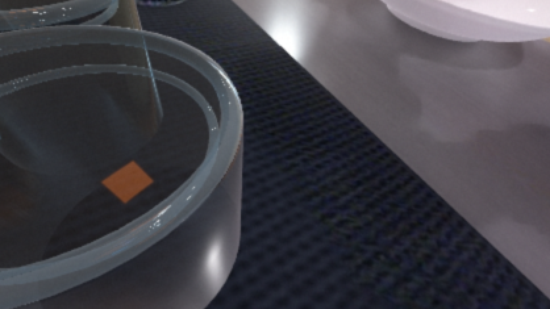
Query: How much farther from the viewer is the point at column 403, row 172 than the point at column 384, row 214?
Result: 2.1 cm
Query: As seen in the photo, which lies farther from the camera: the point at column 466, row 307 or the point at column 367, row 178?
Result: the point at column 367, row 178
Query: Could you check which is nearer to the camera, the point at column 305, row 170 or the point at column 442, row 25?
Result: the point at column 305, row 170
